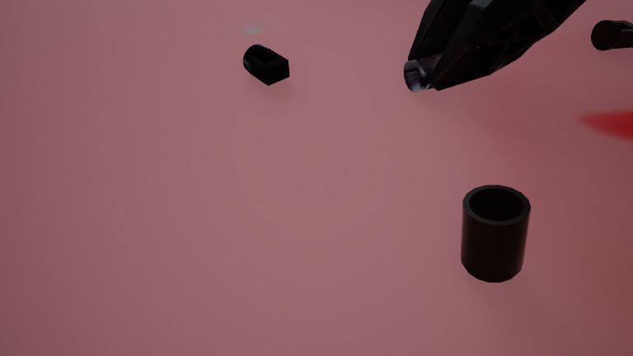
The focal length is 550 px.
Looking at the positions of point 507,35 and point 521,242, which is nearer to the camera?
point 521,242

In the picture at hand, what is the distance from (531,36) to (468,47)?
0.02m

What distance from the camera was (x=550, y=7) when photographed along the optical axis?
0.18 m

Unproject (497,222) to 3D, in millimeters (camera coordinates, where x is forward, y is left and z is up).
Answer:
(119, -39, -10)

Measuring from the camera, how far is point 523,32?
0.18 meters

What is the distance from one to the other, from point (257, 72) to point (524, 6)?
3.75 inches

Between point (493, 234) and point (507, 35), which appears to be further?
point (507, 35)

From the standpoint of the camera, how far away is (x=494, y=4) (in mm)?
175

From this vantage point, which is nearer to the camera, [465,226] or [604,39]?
[465,226]

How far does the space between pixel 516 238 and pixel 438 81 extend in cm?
8.4

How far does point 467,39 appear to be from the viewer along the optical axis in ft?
0.59

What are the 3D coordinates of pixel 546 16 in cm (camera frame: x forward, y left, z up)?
(17.5, -7.3, 5.1)

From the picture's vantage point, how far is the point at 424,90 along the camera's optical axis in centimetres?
19.7

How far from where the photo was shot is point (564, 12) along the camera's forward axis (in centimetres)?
17.8

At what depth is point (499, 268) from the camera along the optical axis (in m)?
0.13

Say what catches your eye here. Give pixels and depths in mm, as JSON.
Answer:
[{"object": "shiny dark grey block", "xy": [414, 72], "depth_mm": 194}, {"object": "black hollow cylinder", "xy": [486, 247], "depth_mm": 123}]

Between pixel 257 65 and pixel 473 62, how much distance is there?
0.255 feet

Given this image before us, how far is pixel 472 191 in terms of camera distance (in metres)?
0.13
